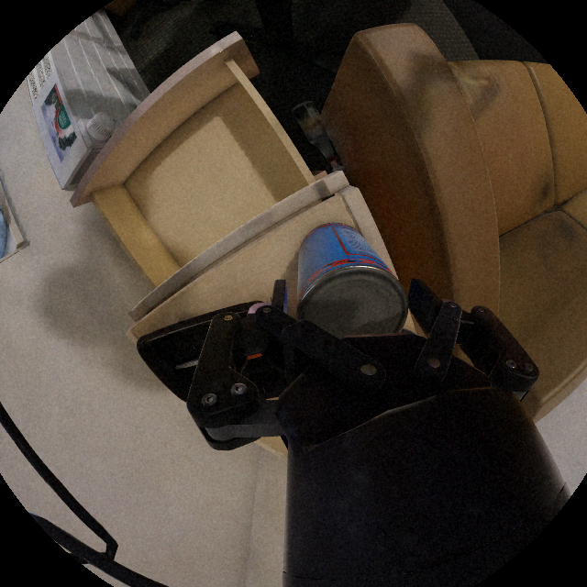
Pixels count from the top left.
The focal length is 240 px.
From the camera's viewpoint, is point (417, 204) closer in than point (367, 524)? No
What's the camera's distance to point (437, 94), in cm? Leave out the unit. 17.1
Guess how far point (410, 150) is from the lens. Give it in cm. Leave out the unit. 23.4
In this picture, how far from the camera is point (60, 189), in cm? Leave out the unit. 30.3
So how far away from us is point (185, 330) in this picture, in cm? Leave out the unit. 30.6
